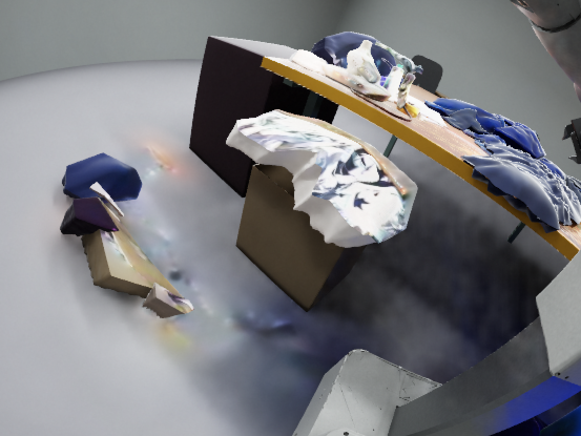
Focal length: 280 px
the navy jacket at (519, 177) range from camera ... 529 mm
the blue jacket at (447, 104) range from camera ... 1100 mm
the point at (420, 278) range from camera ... 1364 mm
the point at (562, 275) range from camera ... 263 mm
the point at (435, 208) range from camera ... 2050 mm
